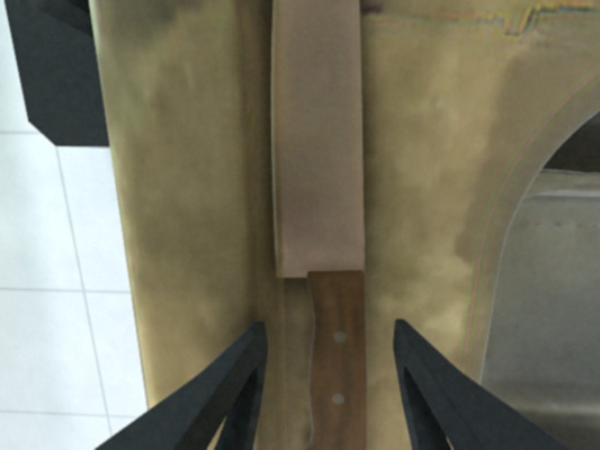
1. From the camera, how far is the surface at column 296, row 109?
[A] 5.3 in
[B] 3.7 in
B
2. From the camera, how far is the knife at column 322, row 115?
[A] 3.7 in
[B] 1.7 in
A
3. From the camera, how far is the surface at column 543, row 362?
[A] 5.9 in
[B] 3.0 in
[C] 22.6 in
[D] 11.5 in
D
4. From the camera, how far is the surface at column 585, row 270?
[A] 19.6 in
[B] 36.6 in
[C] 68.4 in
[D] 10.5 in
D
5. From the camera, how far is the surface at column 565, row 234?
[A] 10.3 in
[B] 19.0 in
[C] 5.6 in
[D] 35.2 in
A
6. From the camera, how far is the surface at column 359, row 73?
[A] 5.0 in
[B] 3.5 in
B
